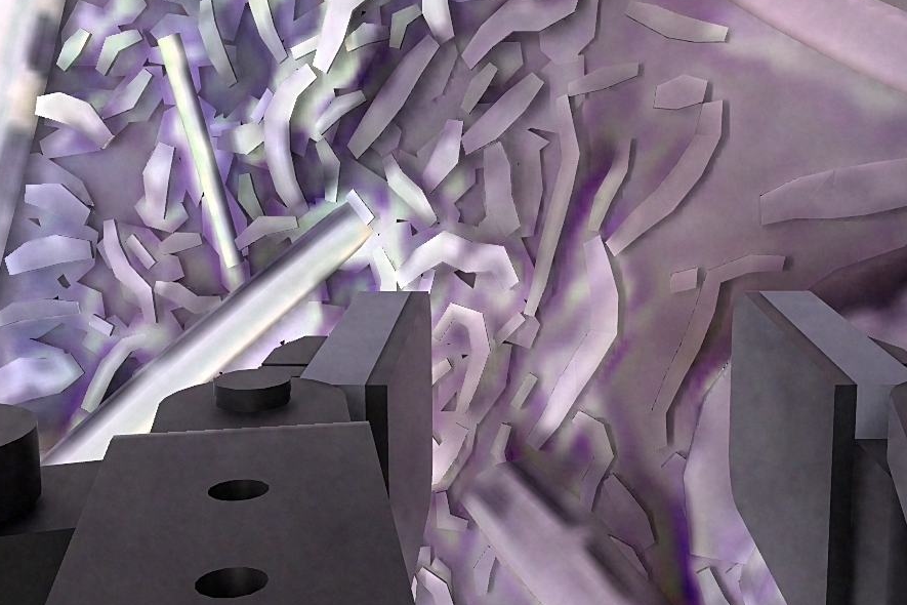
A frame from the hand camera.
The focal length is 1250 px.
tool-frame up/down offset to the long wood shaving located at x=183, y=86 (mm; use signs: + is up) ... 25
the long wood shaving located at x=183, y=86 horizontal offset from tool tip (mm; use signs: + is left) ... 74
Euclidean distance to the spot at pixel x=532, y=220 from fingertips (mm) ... 119
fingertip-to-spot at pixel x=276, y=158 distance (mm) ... 146
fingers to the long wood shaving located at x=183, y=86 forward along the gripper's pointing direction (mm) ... 139
